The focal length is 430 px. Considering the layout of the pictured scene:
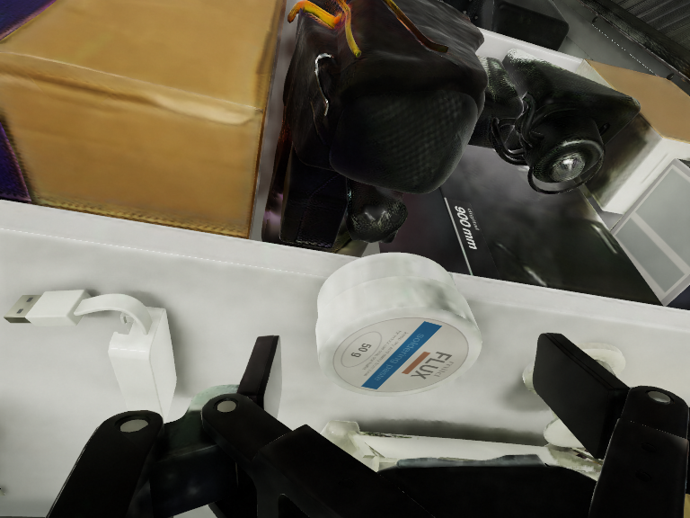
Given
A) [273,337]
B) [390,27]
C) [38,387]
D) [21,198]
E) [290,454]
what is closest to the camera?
[290,454]

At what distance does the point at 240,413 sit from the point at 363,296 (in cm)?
6.9

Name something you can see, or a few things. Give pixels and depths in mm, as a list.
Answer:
- white usb adapter [138, 355]: 171 mm
- black gadget [552, 138]: 426 mm

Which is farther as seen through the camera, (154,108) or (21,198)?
(21,198)

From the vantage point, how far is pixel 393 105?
32.2 cm

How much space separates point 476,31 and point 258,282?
0.42 meters

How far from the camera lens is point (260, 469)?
7.9 cm

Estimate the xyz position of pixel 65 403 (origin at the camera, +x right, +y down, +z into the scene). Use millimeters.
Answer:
(-164, 85, 251)

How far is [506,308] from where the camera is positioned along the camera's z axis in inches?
7.89

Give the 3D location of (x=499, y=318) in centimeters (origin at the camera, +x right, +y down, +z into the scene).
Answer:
(7.5, 2.9, 20.6)

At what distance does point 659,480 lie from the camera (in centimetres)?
7.1

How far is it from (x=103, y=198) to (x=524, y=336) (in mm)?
275

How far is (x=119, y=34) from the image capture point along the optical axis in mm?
270

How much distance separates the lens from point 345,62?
325 millimetres

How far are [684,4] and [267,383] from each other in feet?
2.67

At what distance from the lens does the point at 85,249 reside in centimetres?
16.3

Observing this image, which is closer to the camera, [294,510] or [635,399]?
[294,510]

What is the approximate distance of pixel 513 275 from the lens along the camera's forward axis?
1.184 ft
